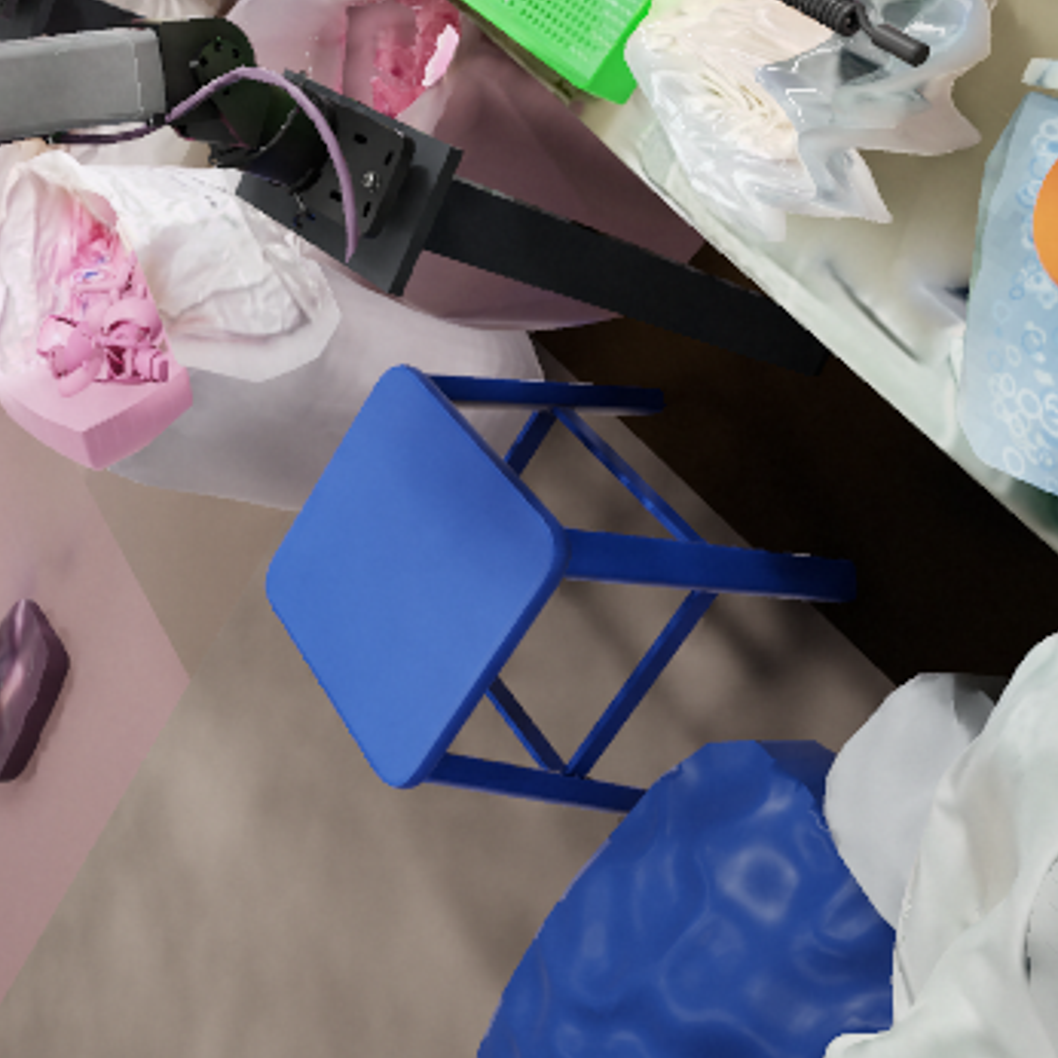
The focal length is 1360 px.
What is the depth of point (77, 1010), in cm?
206.9
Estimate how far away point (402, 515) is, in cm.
118.6
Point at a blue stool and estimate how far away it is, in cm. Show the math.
Position in the image: (383, 573)
Edges: (370, 761), (632, 471)
Apparent size = sqrt((632 - 370)**2 + (761 - 471)**2) = 391 px
Real size ~ 36.2 cm
Depth = focal length * real size / apparent size = 1360 * 36.2 / 391 = 125.9 cm
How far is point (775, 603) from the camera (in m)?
1.338
